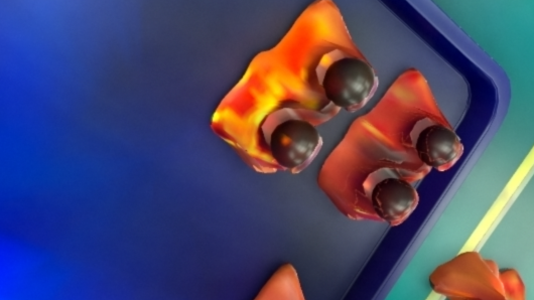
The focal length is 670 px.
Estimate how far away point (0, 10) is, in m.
0.227
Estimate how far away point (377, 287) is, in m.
0.357
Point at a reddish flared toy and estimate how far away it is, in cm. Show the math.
Position in the image: (405, 147)
Endpoints: (339, 210), (440, 109)
Span in pixels = √((440 − 339)² + (210 − 109)²) = 143 px
Physical span ≈ 6.9 cm
Depth = focal length × physical span / span in pixels = 670 × 6.9 / 143 = 32.3 cm
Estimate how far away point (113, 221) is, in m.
0.278
